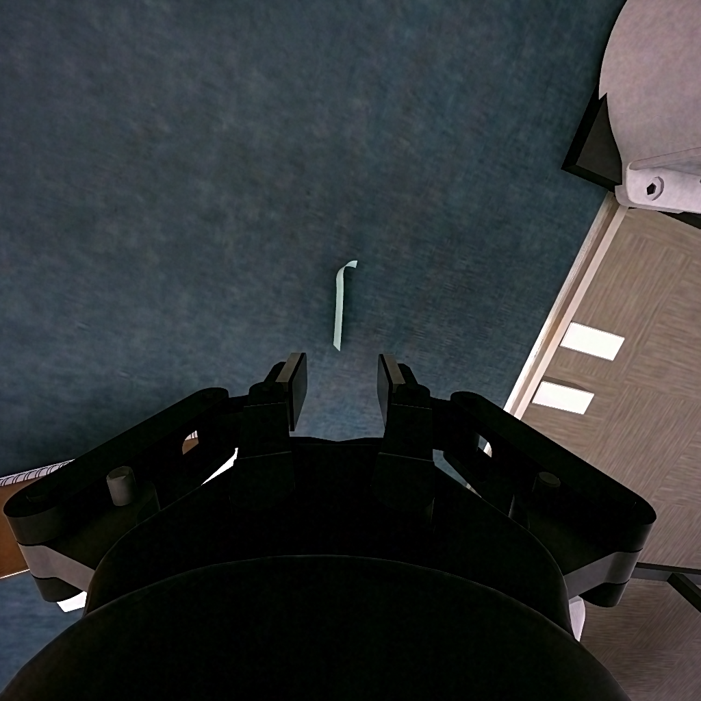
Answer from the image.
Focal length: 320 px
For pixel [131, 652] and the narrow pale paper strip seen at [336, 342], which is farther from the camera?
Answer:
the narrow pale paper strip seen at [336, 342]
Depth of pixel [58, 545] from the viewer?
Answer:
6.4 centimetres
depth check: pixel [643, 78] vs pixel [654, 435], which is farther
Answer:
pixel [654, 435]
